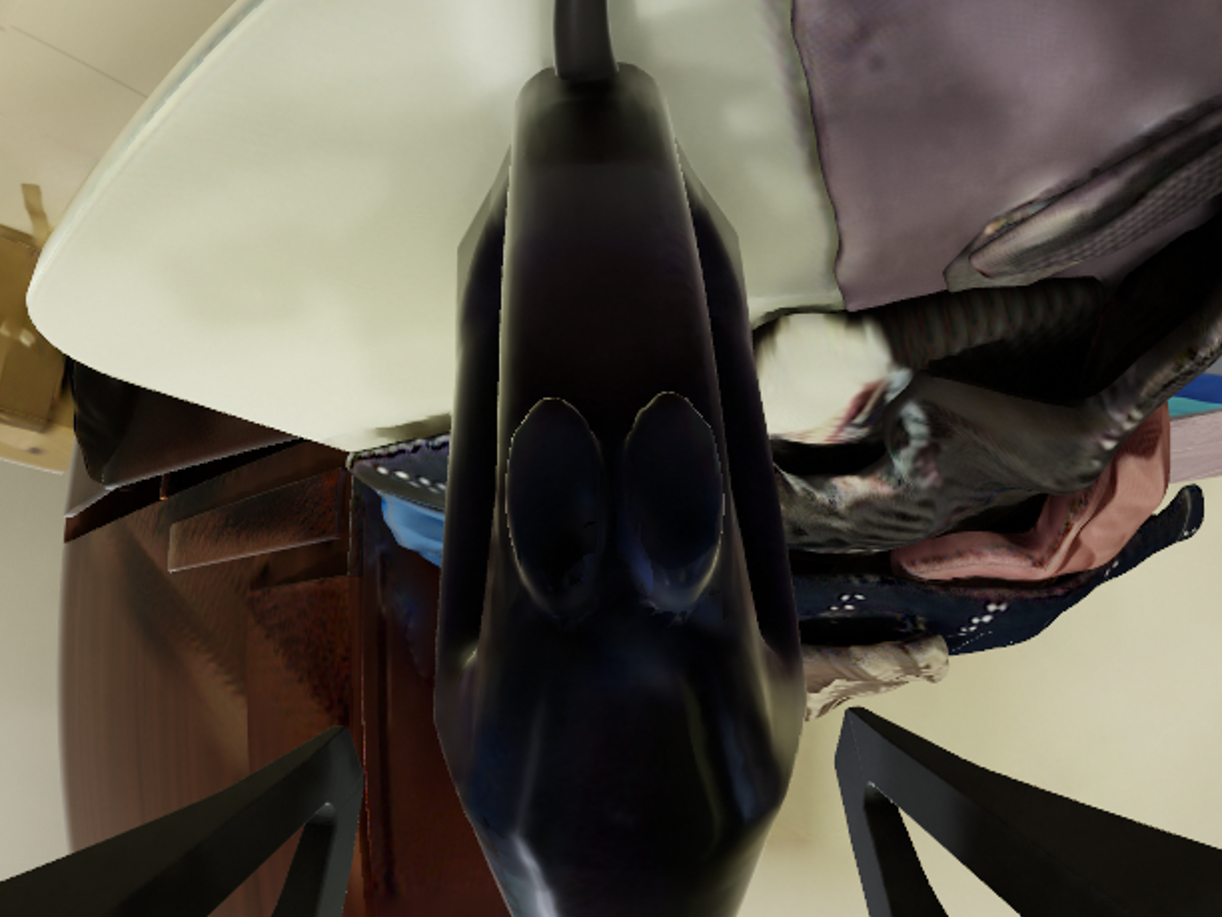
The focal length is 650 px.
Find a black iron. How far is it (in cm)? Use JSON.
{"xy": [629, 406], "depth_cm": 8.4}
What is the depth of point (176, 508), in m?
0.637
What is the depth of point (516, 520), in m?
0.076
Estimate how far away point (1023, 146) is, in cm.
13.6
